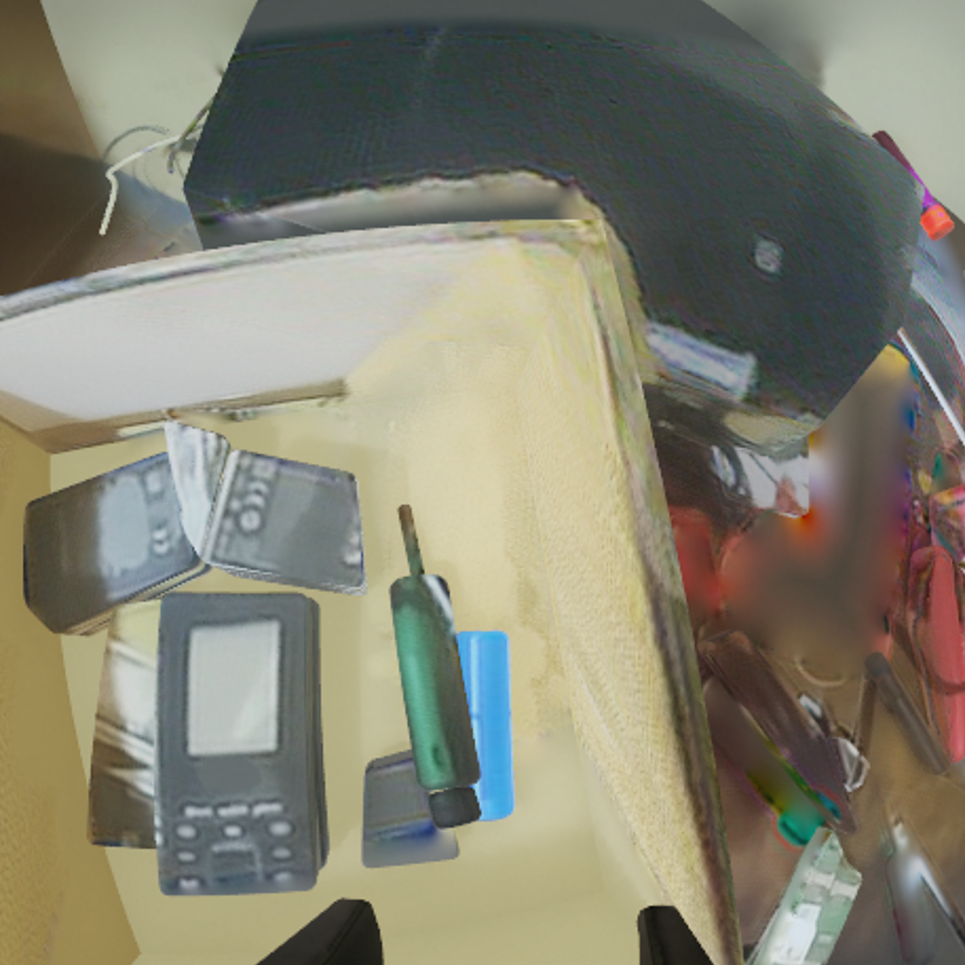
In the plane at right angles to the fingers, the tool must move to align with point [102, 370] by 12.5 centimetres left and 8.1 centimetres up.
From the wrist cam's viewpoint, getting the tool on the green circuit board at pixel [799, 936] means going down.
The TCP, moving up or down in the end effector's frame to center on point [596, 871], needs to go 10.2 centimetres down.
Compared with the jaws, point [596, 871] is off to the right.
